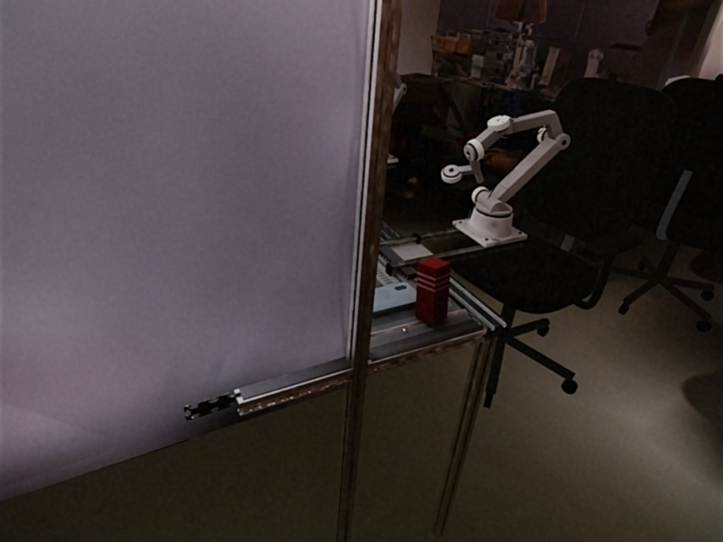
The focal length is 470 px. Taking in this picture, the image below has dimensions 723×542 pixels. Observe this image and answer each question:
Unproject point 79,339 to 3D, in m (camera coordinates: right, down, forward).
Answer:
(-0.359, 0.087, 0.599)

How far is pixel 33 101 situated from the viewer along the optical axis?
460 millimetres

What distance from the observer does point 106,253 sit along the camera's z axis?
0.563m

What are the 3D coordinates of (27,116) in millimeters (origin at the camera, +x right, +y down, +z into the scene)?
(-330, -152, 464)

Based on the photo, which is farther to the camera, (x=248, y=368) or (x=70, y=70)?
(x=248, y=368)

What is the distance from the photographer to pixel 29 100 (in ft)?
1.504

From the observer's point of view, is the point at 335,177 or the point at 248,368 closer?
the point at 335,177

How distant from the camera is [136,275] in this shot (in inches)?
23.38

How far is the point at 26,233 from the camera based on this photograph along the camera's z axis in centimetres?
51.3

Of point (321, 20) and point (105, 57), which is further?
point (321, 20)

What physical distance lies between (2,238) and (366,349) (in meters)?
0.530

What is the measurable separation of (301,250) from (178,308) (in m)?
0.187

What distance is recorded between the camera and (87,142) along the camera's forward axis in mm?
499

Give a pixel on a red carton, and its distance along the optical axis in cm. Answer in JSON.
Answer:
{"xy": [440, 272], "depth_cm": 89.7}

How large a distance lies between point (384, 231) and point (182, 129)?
824 millimetres

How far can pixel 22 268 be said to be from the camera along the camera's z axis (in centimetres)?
52.8

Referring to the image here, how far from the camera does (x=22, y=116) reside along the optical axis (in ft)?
1.515

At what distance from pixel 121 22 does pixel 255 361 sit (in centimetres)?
49.2
